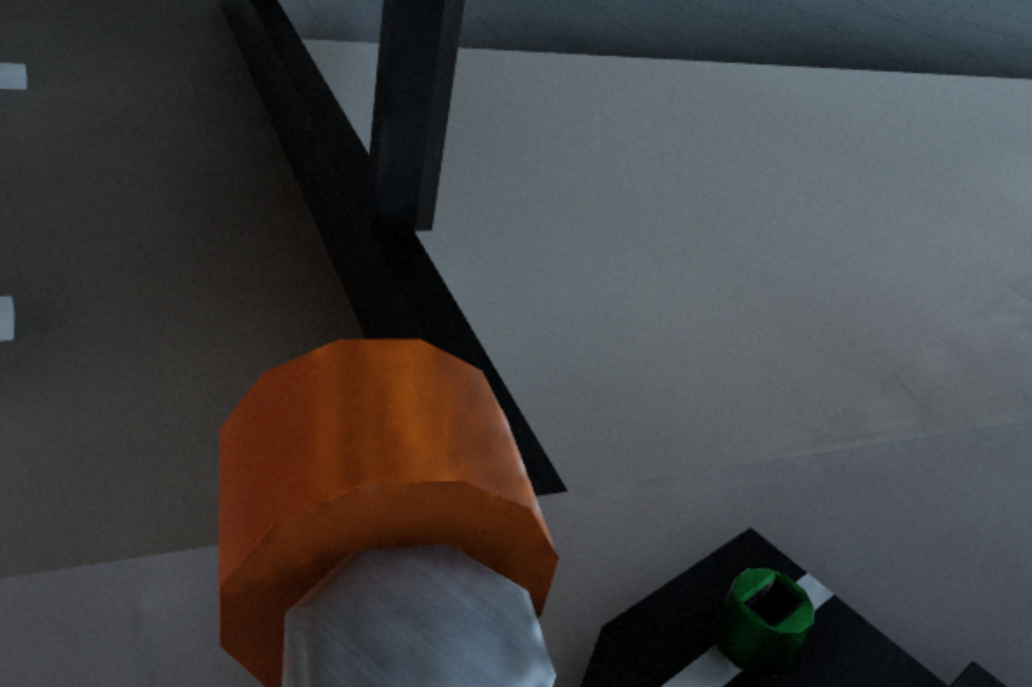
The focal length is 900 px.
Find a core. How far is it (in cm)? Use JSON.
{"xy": [752, 630], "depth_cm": 14.8}
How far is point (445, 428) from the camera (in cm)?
11.8
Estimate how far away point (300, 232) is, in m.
1.766
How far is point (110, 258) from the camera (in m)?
1.577
